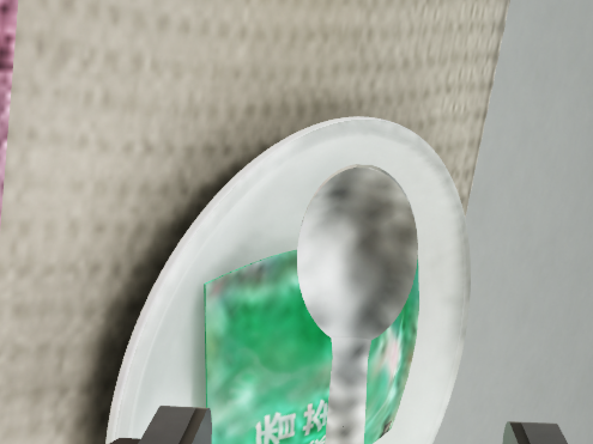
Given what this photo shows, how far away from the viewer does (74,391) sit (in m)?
0.31

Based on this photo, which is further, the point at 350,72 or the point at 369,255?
the point at 350,72

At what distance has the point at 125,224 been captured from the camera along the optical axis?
1.013 ft

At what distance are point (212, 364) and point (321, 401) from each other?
1.83 inches

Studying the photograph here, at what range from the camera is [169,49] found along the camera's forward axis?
1.000 feet

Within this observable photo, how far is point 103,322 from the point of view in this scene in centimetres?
31.2

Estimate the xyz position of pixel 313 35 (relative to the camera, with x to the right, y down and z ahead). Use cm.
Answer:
(0.5, -5.9, 34.8)

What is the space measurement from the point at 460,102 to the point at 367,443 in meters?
0.14

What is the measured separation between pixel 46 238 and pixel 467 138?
7.89 inches

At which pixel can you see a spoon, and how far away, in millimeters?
(363, 287), 167 millimeters

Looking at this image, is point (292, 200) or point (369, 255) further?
point (292, 200)

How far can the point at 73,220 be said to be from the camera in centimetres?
29.5

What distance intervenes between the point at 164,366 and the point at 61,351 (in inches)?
1.31

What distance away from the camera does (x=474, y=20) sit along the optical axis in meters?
0.42

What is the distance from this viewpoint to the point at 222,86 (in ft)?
1.06

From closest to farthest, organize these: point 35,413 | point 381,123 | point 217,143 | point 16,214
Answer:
point 16,214 < point 35,413 < point 217,143 < point 381,123

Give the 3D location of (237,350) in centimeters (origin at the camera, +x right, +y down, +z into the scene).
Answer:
(-1.8, 3.9, 33.6)

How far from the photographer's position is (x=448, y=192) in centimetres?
39.4
